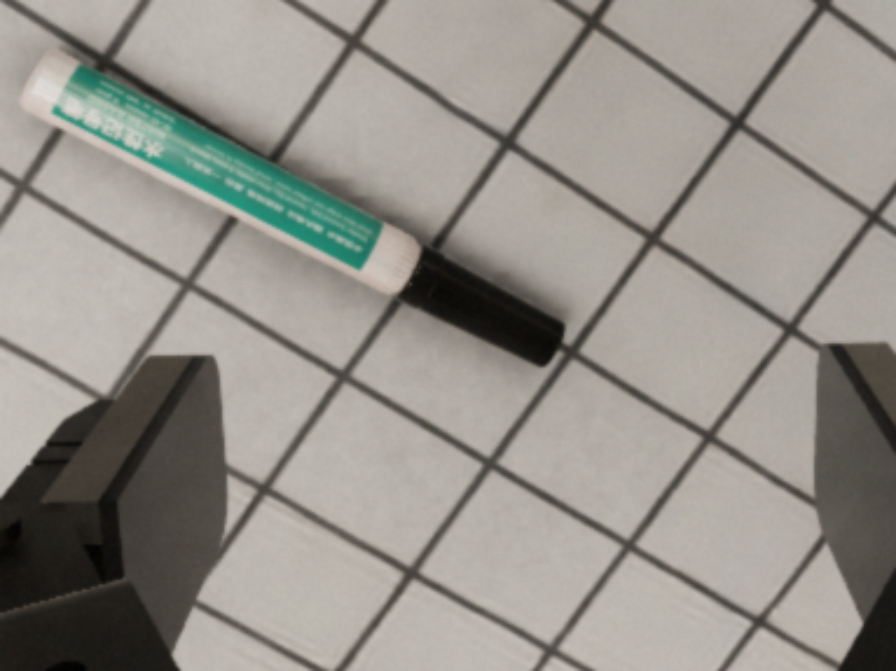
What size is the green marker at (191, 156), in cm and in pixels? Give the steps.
Actual size ≈ 10.3 cm
Opposite edges: (30, 74), (413, 270)
Apparent size = √((413 − 30)² + (270 − 74)²) = 430 px
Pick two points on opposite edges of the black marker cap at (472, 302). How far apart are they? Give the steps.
Actual size ≈ 4.3 cm
Opposite edges: (414, 273), (558, 345)
Apparent size = √((558 − 414)² + (345 − 273)²) = 161 px
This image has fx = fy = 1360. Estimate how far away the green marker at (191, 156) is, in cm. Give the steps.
Distance from the camera = focal length × actual size ÷ apparent size = 1360 × 10.3 ÷ 430 = 32.6 cm
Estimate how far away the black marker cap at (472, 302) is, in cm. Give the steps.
Distance from the camera = focal length × actual size ÷ apparent size = 1360 × 4.3 ÷ 161 = 36.3 cm
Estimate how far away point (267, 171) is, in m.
0.339
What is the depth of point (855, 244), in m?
0.375
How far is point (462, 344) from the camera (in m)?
0.367
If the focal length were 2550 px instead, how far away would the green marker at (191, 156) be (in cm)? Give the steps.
Distance from the camera = focal length × actual size ÷ apparent size = 2550 × 10.3 ÷ 430 = 61.1 cm
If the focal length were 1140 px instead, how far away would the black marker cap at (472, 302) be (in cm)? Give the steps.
Distance from the camera = focal length × actual size ÷ apparent size = 1140 × 4.3 ÷ 161 = 30.4 cm
